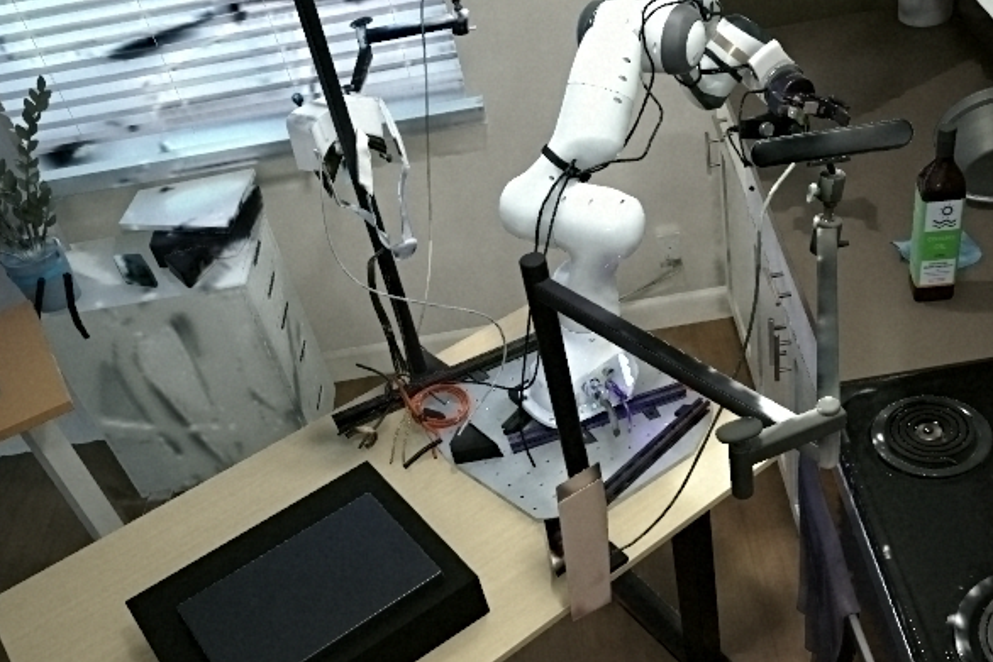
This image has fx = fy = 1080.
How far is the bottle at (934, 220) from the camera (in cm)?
178.5
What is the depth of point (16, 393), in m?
2.461
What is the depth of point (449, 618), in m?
1.633
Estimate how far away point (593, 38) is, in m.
1.665
